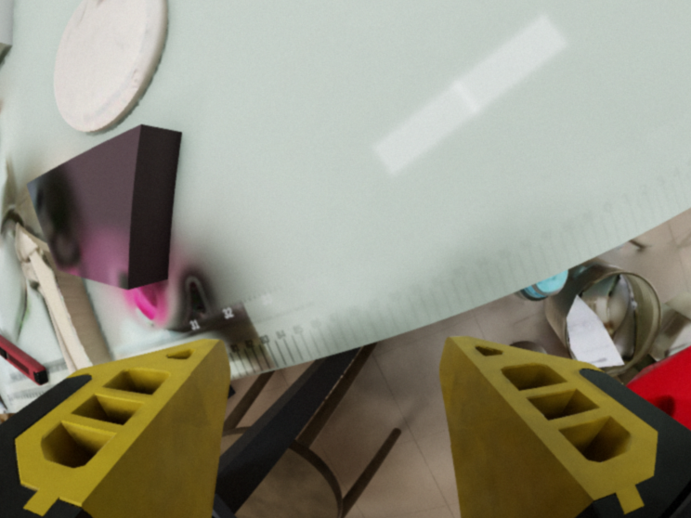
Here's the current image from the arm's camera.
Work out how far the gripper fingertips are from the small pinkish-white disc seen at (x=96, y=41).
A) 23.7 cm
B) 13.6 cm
A
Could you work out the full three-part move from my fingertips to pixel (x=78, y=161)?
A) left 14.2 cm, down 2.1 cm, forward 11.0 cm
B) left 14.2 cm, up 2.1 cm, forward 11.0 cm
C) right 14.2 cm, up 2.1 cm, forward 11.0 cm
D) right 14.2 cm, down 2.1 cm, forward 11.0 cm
B
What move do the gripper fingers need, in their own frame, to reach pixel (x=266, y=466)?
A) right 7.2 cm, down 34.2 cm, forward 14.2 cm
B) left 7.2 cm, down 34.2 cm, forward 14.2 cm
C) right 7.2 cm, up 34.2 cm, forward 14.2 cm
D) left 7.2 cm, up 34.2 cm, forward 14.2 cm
B
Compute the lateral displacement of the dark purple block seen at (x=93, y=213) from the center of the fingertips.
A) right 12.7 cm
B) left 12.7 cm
B
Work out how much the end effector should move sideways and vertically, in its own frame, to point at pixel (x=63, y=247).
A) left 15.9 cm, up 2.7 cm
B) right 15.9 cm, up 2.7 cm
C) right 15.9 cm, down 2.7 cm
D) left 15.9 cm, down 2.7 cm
D
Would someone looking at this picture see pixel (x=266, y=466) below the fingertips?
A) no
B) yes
B
